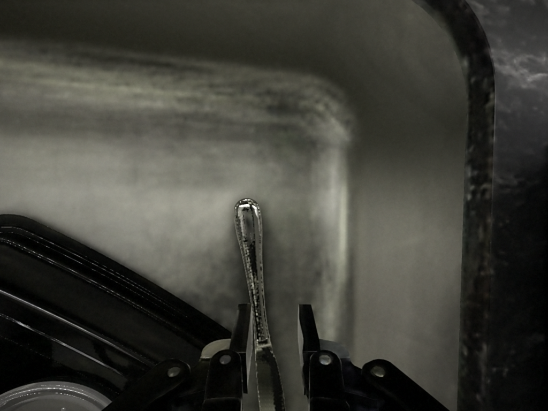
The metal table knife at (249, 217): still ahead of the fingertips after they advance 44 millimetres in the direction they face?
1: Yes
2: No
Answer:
1
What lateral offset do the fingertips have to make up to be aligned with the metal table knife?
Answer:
19 millimetres left
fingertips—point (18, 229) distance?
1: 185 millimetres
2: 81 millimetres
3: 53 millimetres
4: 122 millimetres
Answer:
1
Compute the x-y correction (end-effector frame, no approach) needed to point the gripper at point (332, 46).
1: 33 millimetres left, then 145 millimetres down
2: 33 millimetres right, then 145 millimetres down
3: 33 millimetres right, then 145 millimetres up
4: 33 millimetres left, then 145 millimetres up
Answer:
3
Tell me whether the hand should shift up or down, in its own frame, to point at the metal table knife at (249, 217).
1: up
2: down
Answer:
1
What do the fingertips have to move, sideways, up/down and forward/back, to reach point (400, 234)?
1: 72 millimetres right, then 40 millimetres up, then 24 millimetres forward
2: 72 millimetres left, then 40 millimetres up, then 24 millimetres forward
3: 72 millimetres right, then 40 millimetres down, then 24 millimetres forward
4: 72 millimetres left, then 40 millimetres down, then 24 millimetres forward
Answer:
1
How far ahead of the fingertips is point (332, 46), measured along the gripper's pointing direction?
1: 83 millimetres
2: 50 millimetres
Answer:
2
